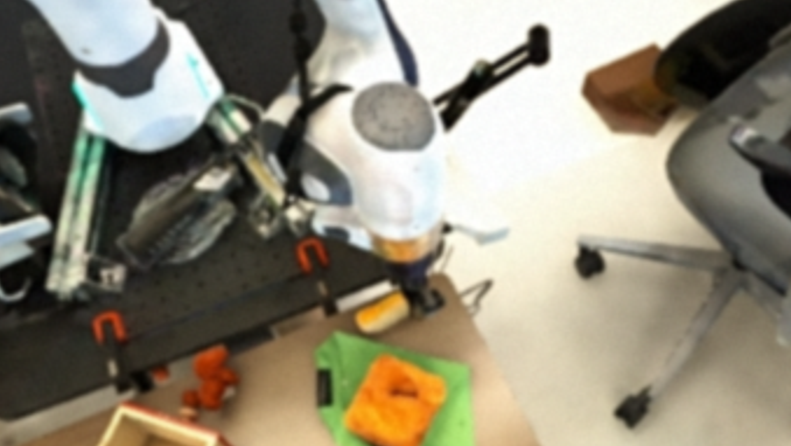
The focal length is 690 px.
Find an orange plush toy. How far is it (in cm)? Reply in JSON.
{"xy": [393, 388], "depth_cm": 78.7}
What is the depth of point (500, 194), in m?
1.83
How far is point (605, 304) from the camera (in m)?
1.68
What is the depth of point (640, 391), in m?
1.58
